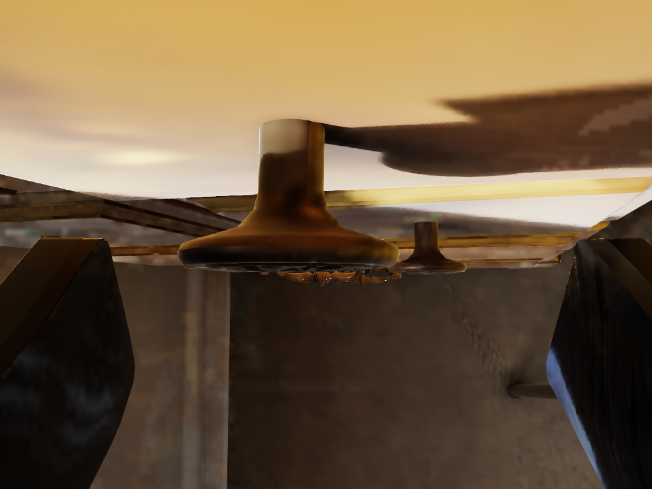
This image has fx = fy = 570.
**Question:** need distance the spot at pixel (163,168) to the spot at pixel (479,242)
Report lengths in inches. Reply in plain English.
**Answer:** Going straight from the spot at pixel (163,168) to the spot at pixel (479,242) covers 9.7 in.

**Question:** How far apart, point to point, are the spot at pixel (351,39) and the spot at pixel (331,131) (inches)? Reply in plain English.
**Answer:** The direct distance between the spot at pixel (351,39) and the spot at pixel (331,131) works out to 1.3 in.

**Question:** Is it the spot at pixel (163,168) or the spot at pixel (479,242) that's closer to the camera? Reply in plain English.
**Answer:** Comparing the spot at pixel (163,168) with the spot at pixel (479,242), the nearer to the camera is the spot at pixel (163,168).

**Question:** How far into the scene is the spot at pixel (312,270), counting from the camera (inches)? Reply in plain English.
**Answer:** The camera depth at the spot at pixel (312,270) is 3.2 in.

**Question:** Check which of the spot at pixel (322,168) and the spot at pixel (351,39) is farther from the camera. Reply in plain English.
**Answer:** Depth comparison of the spot at pixel (322,168) and the spot at pixel (351,39): the farther is the spot at pixel (322,168).

